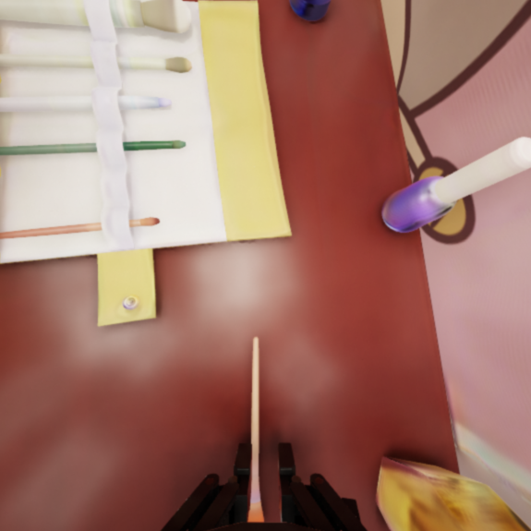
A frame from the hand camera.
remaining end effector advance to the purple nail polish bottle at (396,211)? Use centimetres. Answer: 1.6 cm
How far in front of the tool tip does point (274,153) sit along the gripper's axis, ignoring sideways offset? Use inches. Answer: 0.6 in
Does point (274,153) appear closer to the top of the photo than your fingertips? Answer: yes
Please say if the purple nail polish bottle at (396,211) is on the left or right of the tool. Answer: right
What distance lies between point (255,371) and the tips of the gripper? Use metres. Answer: 0.044 m
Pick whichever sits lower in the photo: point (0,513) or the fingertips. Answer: point (0,513)
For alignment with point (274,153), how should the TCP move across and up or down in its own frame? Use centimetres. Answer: right 0.7 cm, up 19.2 cm
